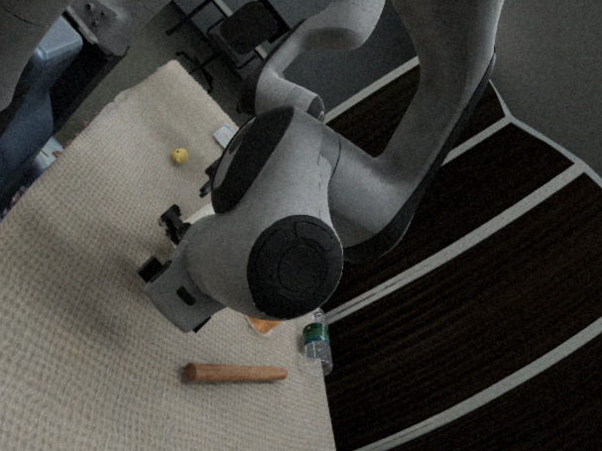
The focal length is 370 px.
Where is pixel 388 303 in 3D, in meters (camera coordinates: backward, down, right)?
(-1.190, 0.261, 0.294)

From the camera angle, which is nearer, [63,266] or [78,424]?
[78,424]

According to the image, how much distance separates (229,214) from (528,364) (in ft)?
3.13

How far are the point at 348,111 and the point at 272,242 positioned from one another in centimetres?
145.8

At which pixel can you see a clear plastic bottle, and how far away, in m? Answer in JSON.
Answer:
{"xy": [317, 355], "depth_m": 0.725}

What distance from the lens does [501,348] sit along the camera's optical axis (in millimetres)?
890

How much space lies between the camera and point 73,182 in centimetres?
45.1

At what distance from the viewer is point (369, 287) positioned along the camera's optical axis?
1.28 metres

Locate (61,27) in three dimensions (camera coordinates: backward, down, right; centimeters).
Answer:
(-55.1, -40.6, -47.0)

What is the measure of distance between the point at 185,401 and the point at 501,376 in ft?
2.78

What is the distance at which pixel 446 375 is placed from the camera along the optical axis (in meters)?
0.94

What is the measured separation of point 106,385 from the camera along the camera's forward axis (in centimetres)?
33.1

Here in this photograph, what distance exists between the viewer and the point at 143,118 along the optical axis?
734 mm

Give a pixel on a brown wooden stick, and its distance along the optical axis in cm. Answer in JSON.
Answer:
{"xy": [193, 373], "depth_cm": 43.4}

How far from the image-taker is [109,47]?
2.374 ft

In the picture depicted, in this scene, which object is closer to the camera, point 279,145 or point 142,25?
point 279,145

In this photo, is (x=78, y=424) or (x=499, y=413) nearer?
(x=78, y=424)

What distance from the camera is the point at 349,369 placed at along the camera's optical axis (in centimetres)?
113.4

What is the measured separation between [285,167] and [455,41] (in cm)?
16.9
